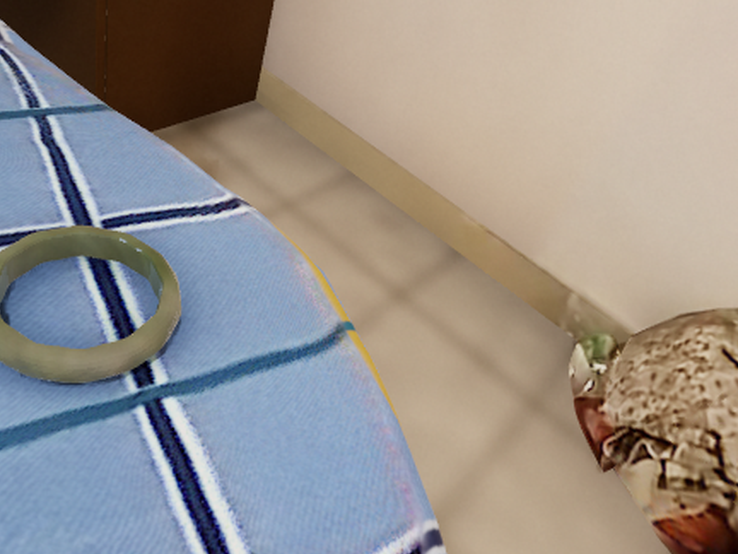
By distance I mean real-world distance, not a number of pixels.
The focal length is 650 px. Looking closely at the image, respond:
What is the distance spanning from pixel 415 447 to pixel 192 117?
2.730ft

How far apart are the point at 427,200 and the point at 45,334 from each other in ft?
3.671

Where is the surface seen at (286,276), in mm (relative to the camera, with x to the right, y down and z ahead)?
(-35, -1, 267)

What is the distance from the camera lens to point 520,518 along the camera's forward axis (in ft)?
3.033

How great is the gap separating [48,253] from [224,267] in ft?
0.210

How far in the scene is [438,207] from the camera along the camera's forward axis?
1.290 meters

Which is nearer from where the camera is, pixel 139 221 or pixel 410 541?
pixel 410 541

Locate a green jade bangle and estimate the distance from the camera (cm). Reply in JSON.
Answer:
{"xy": [62, 359], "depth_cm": 19.8}

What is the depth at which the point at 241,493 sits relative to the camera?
0.649 ft

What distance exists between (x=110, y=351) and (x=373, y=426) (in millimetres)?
91

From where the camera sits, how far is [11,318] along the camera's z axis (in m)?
0.216

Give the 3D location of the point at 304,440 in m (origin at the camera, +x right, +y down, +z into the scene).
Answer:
(-0.022, 0.053, 0.217)

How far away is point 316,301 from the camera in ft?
0.858

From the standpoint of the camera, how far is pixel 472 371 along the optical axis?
3.579 ft

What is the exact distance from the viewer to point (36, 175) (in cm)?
26.6

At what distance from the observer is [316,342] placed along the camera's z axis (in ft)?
0.810
